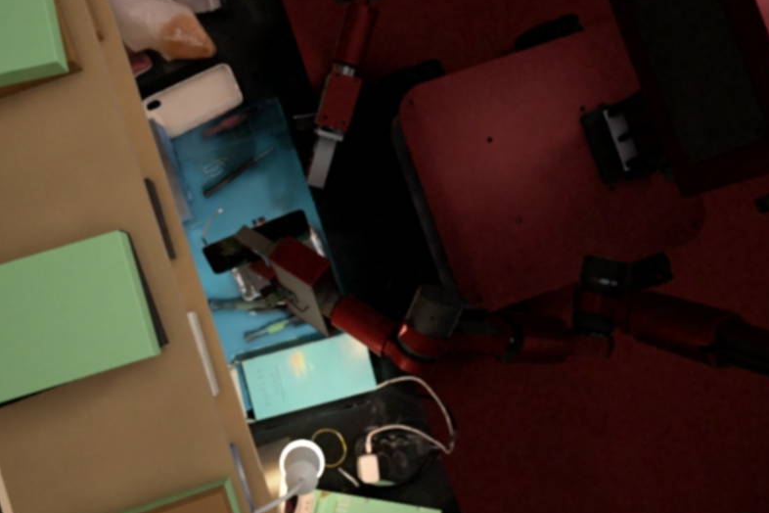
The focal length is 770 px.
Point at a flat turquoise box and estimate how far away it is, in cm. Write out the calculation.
Location: (276, 370)
Opposite edges: (248, 390), (369, 358)
Size in the image = √((369 − 248)² + (390 − 358)²) = 125 px
Actual size ≈ 20.1 cm
Depth = focal length × actual size ÷ size in the image = 770 × 20.1 ÷ 125 = 123.8 cm
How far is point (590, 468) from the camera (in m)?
2.038
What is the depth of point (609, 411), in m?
2.051
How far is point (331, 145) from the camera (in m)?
1.084
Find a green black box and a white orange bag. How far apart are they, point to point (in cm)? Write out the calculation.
Green black box: at (31, 347), depth ≈ 58.9 cm
White orange bag: at (157, 21), depth ≈ 127.3 cm
Gap in the image plane ≈ 45.2 cm
Depth gap = 127.3 − 58.9 = 68.4 cm
Total distance = √(gap in the image plane² + depth gap²) = √(45.2² + 68.4²) = 82.0 cm
